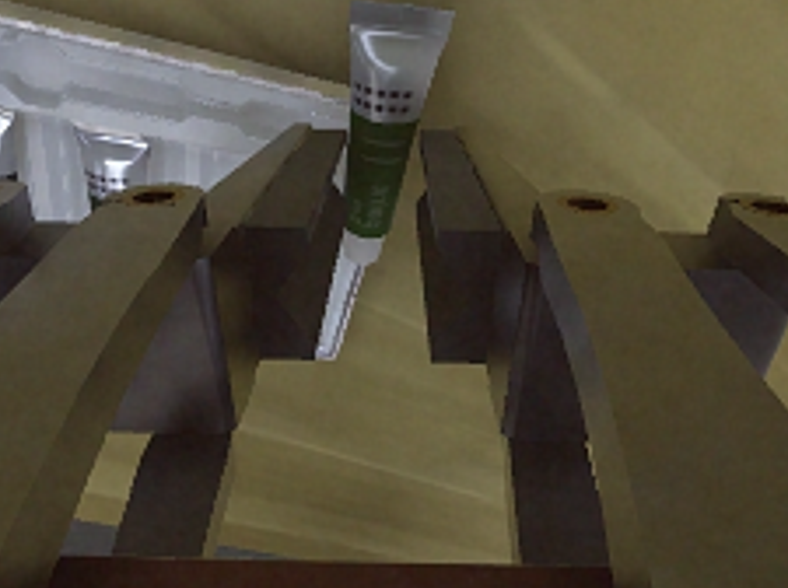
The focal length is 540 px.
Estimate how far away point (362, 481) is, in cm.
28.7
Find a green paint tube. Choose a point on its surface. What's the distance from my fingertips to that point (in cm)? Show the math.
Where the fingertips would meet: pixel (382, 172), depth ≈ 12.0 cm
Green paint tube: pixel (379, 110), depth ≈ 10.8 cm
Forward = object depth - fingertip depth = 10.8 - 12.0 = -1.2 cm
Right of the fingertips ≈ 0.0 cm
Down from the fingertips ≈ -1.0 cm
Straight-line distance = sqrt(forward^2 + right^2 + down^2) = sqrt((-1.2)^2 + 0.0^2 + (-1.0)^2) = 1.6 cm
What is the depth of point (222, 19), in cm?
13.6
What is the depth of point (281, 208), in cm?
7.0
